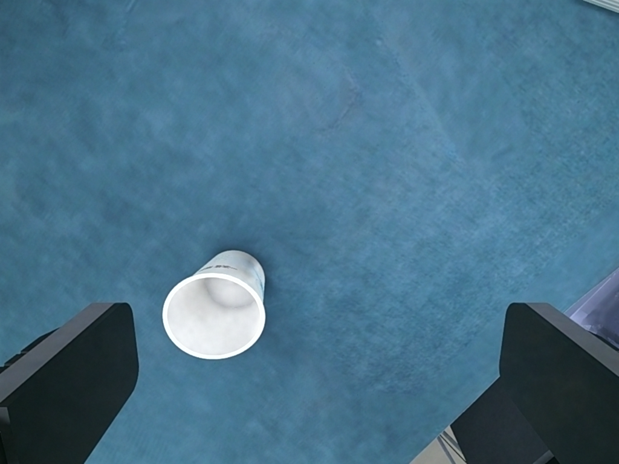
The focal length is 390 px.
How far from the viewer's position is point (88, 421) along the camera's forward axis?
72 mm

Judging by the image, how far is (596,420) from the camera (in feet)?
0.20

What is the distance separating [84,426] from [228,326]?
26.7 centimetres

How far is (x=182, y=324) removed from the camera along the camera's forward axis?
0.30m

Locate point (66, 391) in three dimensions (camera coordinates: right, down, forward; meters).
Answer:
(-0.040, 0.027, 0.065)

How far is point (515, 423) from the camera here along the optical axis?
1.496ft

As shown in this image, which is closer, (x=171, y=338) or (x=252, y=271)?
(x=171, y=338)

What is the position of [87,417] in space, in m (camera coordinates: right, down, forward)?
(-0.040, 0.034, 0.071)

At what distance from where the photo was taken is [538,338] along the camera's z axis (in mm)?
77

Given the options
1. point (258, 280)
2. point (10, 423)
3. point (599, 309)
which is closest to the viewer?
point (10, 423)

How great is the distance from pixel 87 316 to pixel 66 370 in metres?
0.01

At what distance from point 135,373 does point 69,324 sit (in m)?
0.02

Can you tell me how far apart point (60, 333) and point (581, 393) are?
0.09 metres

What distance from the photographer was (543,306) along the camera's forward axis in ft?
0.27

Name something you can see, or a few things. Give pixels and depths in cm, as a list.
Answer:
- white paper cup (224,305): 36.3 cm

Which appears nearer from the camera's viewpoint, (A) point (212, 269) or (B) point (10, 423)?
(B) point (10, 423)

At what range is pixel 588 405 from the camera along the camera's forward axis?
0.06 m

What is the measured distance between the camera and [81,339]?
70mm
